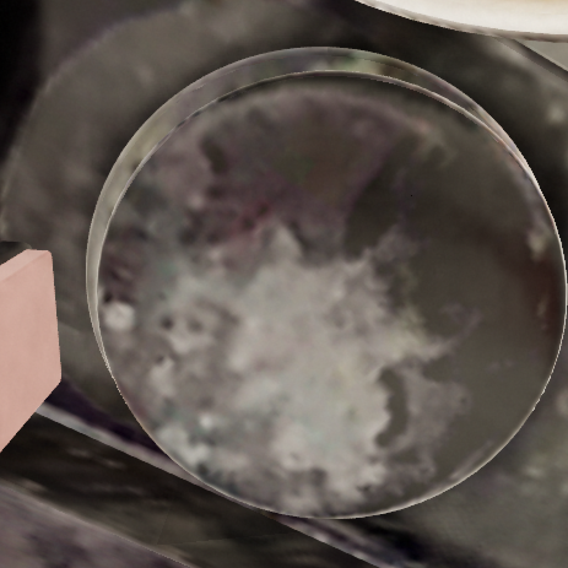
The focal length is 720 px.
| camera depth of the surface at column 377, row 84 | 0.095 m. |
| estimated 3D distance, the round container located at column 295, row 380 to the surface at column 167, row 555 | 0.038 m. |
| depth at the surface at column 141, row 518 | 0.121 m. |
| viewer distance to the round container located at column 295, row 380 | 0.107 m. |
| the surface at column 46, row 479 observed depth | 0.119 m. |
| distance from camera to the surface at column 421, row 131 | 0.096 m. |
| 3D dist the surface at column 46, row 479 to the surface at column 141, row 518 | 0.017 m. |
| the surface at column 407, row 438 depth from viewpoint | 0.109 m. |
